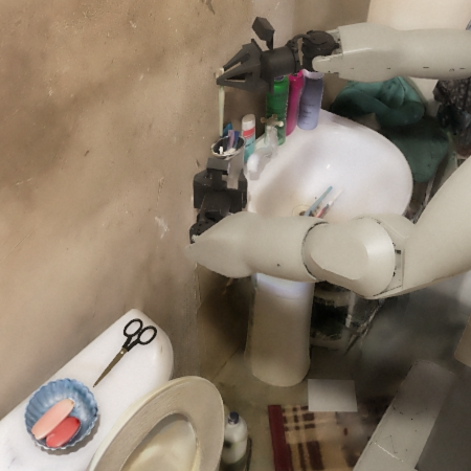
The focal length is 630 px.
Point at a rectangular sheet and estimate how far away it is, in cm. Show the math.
Position in the image: (340, 397)
Endpoints: (307, 395), (355, 395)
Apparent span = 355 - 307 = 48 px
True span ≈ 15.1 cm
Depth = focal length * true span / apparent span = 630 * 15.1 / 48 = 198.2 cm
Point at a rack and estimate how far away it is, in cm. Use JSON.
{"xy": [355, 322], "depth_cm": 204.8}
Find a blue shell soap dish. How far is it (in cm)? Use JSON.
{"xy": [63, 391], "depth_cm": 106.1}
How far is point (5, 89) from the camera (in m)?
0.85
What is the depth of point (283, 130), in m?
1.52
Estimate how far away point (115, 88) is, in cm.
104.0
